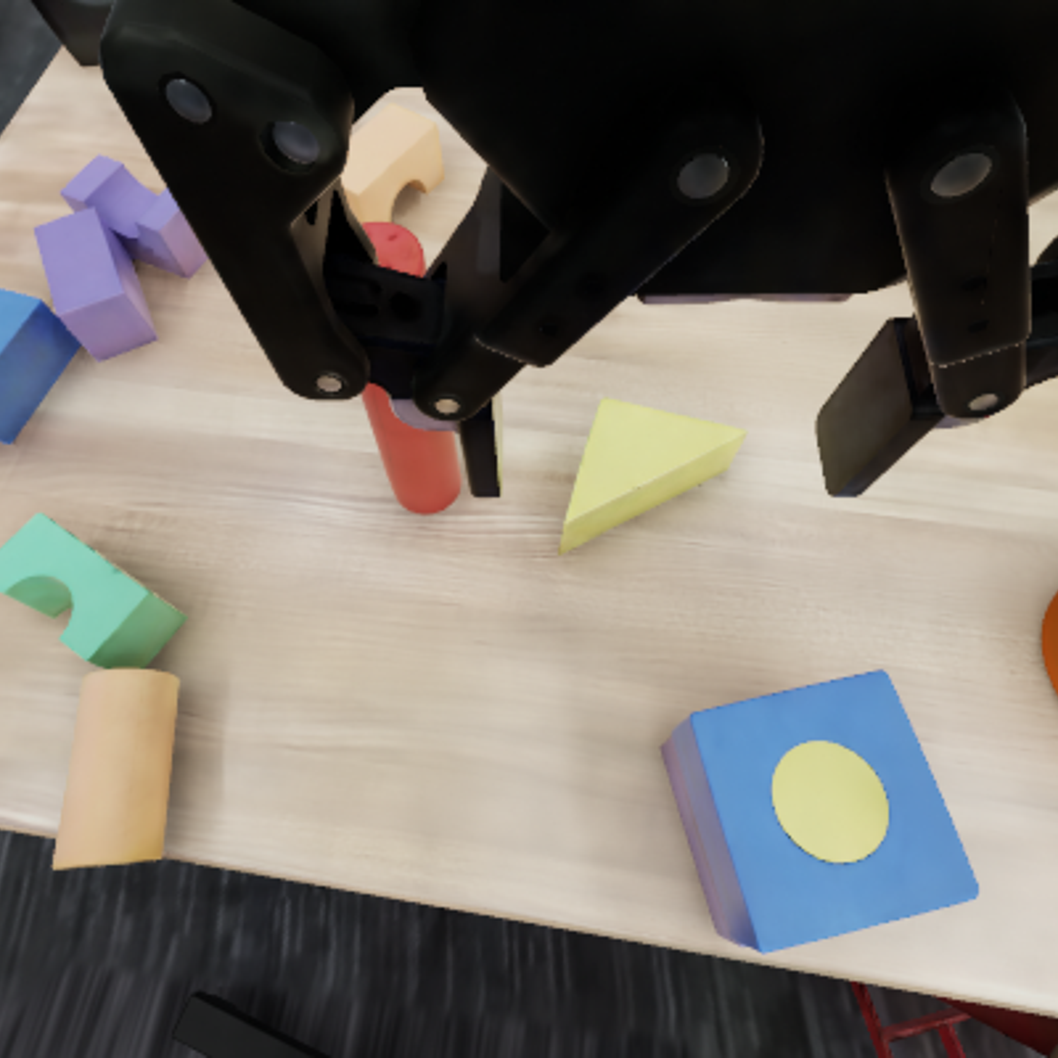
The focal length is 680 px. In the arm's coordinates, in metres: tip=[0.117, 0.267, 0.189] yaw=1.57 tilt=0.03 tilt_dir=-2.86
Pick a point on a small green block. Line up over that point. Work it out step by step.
Small green block: at (38, 548)
Spot straight below the gripper: (598, 653)
Gap right in the image ≈ -0.259 m
Gap up in the image ≈ 0.040 m
Image right, in the arm's axes = (cos(yaw), sin(yaw)) = (cos(1.57), sin(1.57)) = (0.001, 1.000)
Image up, in the arm's axes = (-sin(yaw), cos(yaw)) = (-1.000, 0.001)
Move = gap right × image right + gap up × image up = -0.259 × (0.001, 1.000) + 0.040 × (-1.000, 0.001) = (-0.040, -0.259) m
New position = tip + move = (0.117, 0.267) + (-0.040, -0.259) = (0.077, 0.008) m
Length of the move = √((-0.040)² + (-0.259)²) = 0.262 m
Lined up before moving (within 0.02 m)? 0.262 ≥ 0.02, so no
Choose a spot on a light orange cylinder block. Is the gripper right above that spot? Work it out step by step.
Light orange cylinder block: at (122, 797)
Spot straight below the gripper: (598, 653)
Gap right in the image ≈ -0.194 m
Gap up in the image ≈ -0.067 m
Image right, in the arm's axes = (cos(yaw), sin(yaw)) = (cos(1.57), sin(1.57)) = (0.001, 1.000)
Image up, in the arm's axes = (-sin(yaw), cos(yaw)) = (-1.000, 0.001)
Move = gap right × image right + gap up × image up = -0.194 × (0.001, 1.000) + (-0.067) × (-1.000, 0.001) = (0.067, -0.194) m
New position = tip + move = (0.117, 0.267) + (0.067, -0.194) = (0.184, 0.073) m
Length of the move = √(0.067² + (-0.194)²) = 0.205 m
Lined up (within 0.02 m)? 0.205 ≥ 0.02, so no
